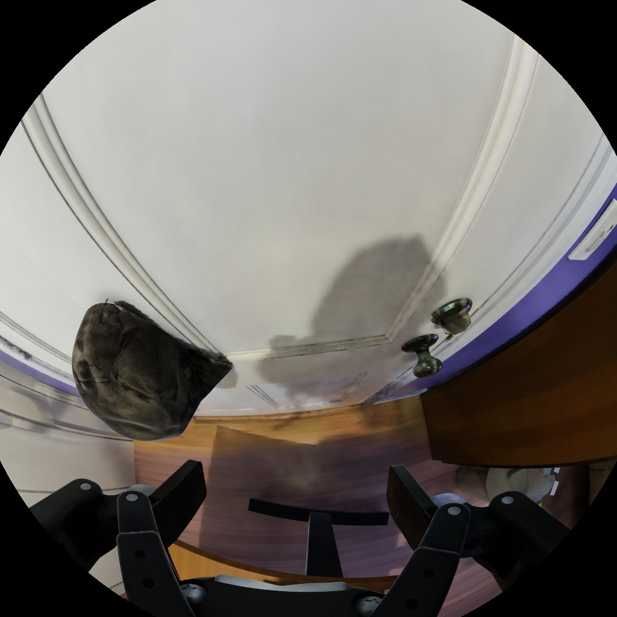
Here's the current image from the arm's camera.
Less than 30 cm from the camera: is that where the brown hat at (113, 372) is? yep
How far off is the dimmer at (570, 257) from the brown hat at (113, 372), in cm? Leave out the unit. 56.2
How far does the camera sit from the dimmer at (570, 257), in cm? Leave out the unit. 18.3
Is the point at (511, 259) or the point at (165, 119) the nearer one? point at (165, 119)
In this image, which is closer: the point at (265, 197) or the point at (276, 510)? point at (265, 197)
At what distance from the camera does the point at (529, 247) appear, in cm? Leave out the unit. 17.3
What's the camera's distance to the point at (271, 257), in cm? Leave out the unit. 18.0
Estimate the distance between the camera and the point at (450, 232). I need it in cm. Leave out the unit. 16.6
